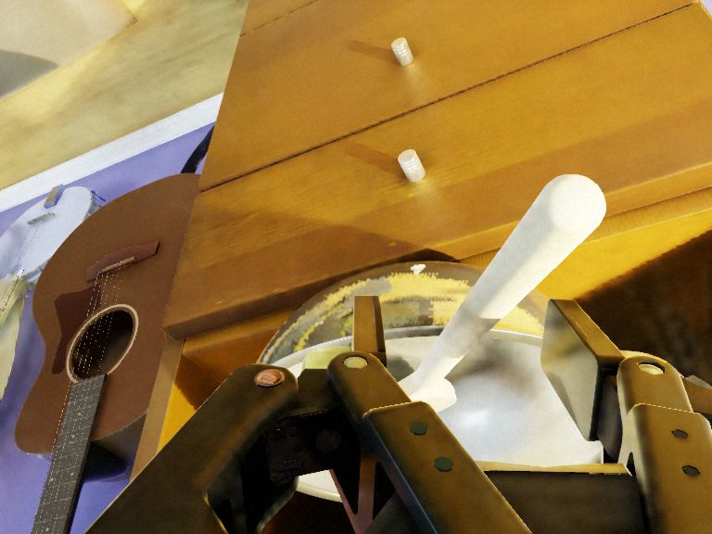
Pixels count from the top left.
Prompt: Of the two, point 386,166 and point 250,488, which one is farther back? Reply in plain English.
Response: Between point 386,166 and point 250,488, the more distant from the lens is point 386,166.

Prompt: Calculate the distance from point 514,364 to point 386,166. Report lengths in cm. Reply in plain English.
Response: The actual distance between point 514,364 and point 386,166 is close to 14cm.

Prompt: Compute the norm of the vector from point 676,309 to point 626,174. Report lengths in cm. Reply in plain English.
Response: The distance of point 676,309 from point 626,174 is about 10cm.

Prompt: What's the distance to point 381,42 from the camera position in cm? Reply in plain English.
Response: Point 381,42 has a depth from the camera of 47cm.

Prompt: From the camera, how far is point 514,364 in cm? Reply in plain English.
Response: Relative to the camera, point 514,364 sits at a depth of 35cm.

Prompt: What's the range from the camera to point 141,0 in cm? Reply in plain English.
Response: Point 141,0 lies at roughly 132cm from the camera.

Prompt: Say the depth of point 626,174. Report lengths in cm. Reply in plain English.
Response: The camera depth at point 626,174 is 29cm.

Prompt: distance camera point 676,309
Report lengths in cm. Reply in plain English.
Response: The camera is separated from point 676,309 by 33cm.

